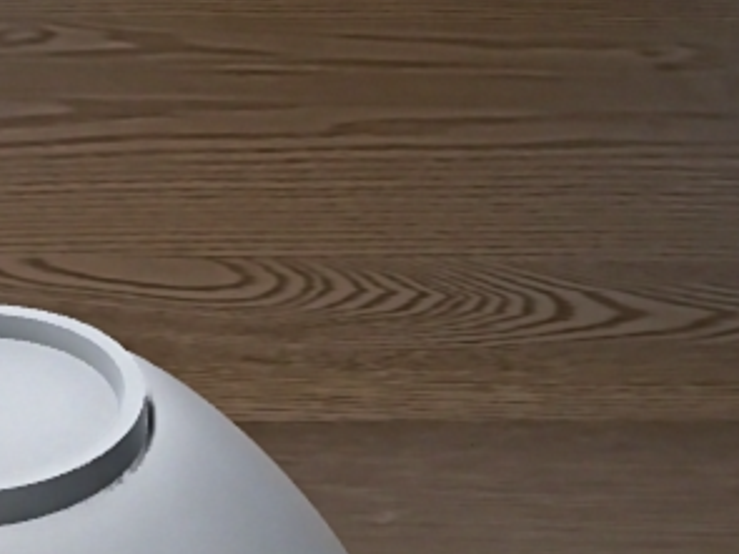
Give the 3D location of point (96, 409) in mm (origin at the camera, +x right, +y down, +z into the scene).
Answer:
(-43, 21, 294)

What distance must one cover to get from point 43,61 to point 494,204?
0.173m

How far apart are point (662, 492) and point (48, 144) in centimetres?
24.0

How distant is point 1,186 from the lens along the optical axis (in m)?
0.552

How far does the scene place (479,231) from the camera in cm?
54.6

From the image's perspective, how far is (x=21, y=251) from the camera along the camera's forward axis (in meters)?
0.518

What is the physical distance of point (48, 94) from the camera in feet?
2.013

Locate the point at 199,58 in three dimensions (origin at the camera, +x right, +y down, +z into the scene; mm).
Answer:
(-59, -75, 647)

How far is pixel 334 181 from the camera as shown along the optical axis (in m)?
0.569

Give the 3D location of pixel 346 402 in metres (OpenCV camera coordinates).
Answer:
(-0.006, 0.031, 0.461)

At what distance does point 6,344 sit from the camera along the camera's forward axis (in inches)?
12.17

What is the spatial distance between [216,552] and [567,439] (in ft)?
0.603

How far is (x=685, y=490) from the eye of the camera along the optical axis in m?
0.436

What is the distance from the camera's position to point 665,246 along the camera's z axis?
0.545m

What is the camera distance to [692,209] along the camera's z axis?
568 millimetres
